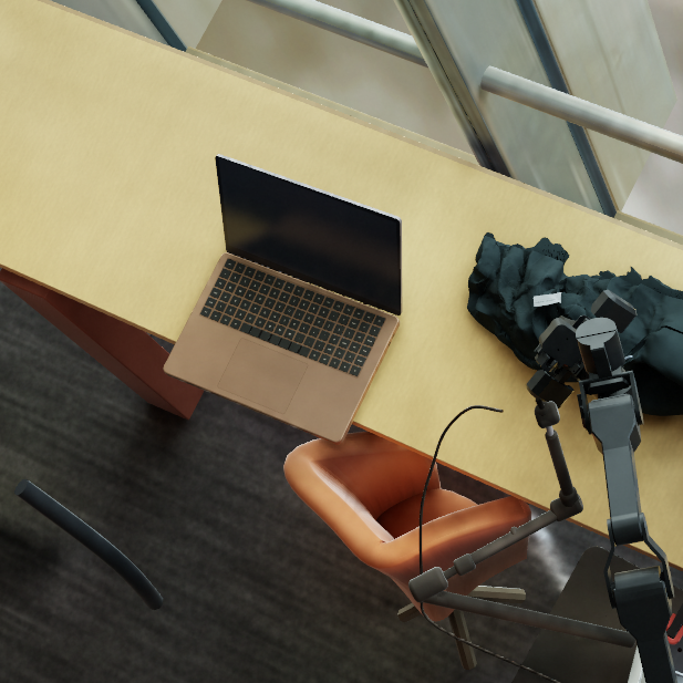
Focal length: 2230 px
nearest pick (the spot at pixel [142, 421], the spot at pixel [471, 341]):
the spot at pixel [471, 341]
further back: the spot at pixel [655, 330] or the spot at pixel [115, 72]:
the spot at pixel [115, 72]
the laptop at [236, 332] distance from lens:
3.53 m
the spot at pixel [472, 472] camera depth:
3.37 m
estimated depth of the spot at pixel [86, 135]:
3.74 m
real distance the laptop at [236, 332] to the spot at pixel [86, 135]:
0.47 m
